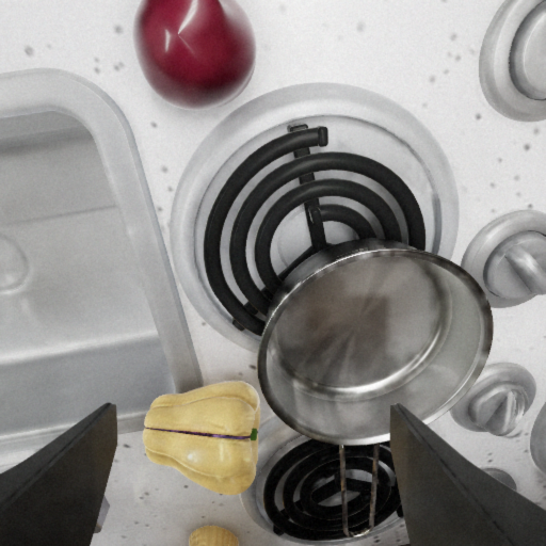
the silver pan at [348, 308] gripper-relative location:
Right by 0.040m; up by 0.017m; forward by 0.076m.
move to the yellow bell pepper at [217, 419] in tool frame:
Left by 0.020m; down by 0.032m; forward by 0.066m.
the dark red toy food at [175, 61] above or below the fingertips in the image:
Above.
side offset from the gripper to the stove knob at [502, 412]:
Right by 0.139m.
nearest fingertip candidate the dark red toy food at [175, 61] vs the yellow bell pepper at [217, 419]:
The yellow bell pepper.
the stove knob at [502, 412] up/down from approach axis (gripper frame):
Down by 0.052m.
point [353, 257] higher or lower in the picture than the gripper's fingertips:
Higher.
